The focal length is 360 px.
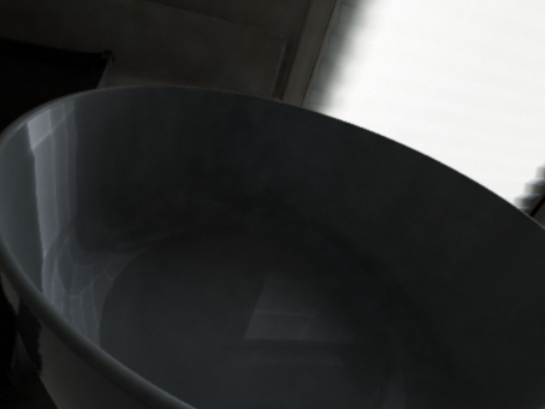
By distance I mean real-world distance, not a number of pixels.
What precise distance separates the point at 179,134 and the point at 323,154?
7.8 cm

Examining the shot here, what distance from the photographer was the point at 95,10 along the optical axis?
1.774 ft

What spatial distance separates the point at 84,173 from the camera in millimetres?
136

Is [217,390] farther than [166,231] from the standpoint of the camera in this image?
No

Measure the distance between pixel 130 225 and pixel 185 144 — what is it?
50mm

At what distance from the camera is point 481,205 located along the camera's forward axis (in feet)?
0.530

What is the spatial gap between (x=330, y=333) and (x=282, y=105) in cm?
11.6

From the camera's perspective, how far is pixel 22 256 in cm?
9.1

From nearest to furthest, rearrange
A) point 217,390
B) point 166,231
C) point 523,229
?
point 217,390
point 523,229
point 166,231

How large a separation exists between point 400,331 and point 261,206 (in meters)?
0.095

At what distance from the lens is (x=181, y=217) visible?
7.33 inches

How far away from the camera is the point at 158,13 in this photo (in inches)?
22.50

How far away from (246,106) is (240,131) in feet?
0.045

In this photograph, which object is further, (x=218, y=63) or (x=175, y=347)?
(x=218, y=63)

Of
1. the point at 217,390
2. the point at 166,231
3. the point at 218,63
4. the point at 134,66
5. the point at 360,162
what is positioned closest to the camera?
the point at 217,390

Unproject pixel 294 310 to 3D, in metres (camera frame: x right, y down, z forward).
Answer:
(0.009, 0.047, 0.158)

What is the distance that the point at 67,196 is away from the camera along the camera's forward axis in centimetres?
12.8

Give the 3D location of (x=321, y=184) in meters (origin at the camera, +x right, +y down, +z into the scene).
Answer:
(0.027, -0.011, 0.209)

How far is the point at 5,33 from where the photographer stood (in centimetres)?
51.7

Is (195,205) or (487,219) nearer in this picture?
(487,219)

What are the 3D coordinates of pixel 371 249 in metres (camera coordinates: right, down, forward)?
(0.051, 0.024, 0.198)

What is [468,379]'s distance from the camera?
134 mm

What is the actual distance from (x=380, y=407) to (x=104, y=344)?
0.326 ft
